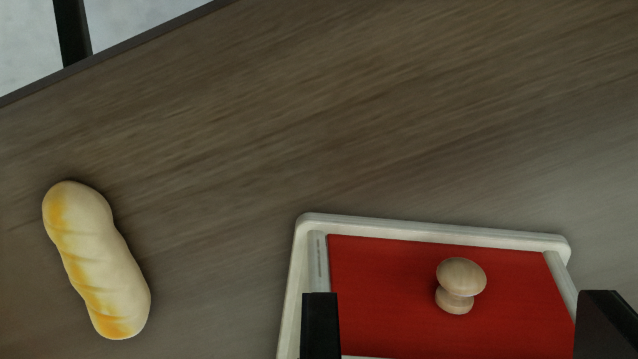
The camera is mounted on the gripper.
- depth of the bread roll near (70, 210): 35.9cm
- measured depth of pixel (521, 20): 33.6cm
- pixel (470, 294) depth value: 33.7cm
